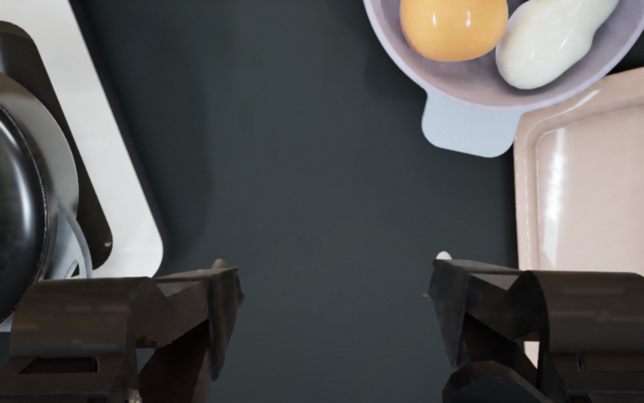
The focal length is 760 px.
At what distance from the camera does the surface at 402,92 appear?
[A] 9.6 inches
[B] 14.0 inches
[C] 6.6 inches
B
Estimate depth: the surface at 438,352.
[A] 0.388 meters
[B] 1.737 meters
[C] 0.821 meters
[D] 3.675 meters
A
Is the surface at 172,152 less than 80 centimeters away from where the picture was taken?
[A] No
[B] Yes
B
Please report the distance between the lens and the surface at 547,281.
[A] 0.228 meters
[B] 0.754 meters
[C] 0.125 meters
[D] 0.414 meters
C
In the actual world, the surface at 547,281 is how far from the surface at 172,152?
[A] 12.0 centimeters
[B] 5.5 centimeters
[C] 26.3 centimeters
C
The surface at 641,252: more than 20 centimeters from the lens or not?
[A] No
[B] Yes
B
